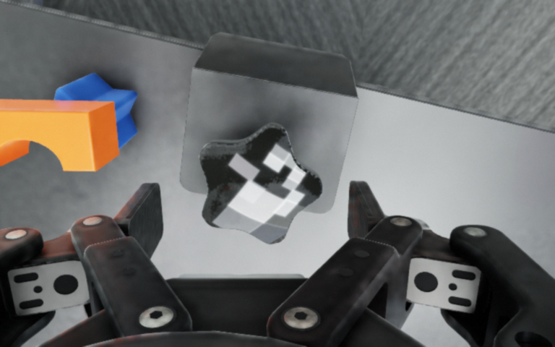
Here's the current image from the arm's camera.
closer one? pixel [205, 296] / pixel [471, 55]
Answer:
Closer: pixel [205, 296]
Give me the range from the camera to pixel [329, 10].
Answer:
The depth is 40.2 inches.
Please tell me the depth of pixel [100, 281] as seen from the camera.
Answer:
About 3.6 inches from the camera.
What distance separates pixel [37, 107] from the camera?
Answer:
Depth: 8.1 inches.
Range to pixel [84, 183]?
Answer:
That's 11.2 inches.
need distance pixel [100, 281] to pixel [205, 296]
Answer:
Roughly 0.8 inches.
Can you tell how far pixel [37, 226] is from the camera?
Answer:
Pixel [37, 226] sits about 11.6 inches away.
